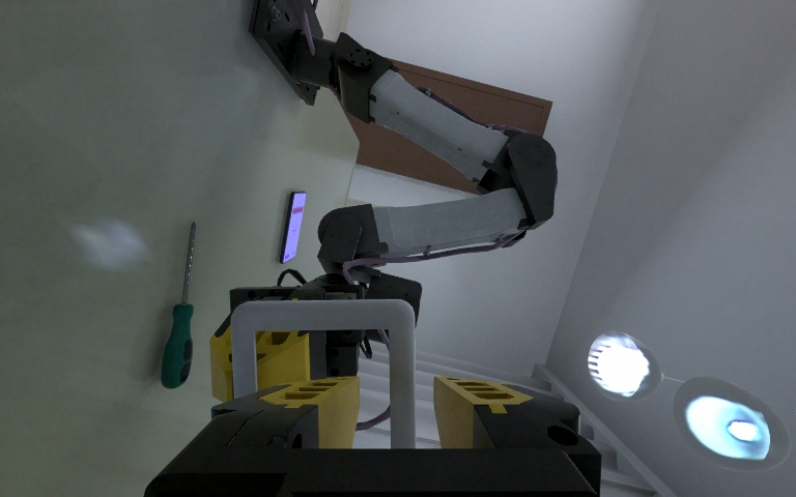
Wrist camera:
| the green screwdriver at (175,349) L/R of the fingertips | left |
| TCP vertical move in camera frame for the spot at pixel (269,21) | up |
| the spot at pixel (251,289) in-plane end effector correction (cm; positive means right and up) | (-10.9, +3.0) |
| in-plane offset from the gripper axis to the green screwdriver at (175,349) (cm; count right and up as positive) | (-25.4, -6.2) |
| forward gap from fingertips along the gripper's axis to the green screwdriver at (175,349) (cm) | 19.1 |
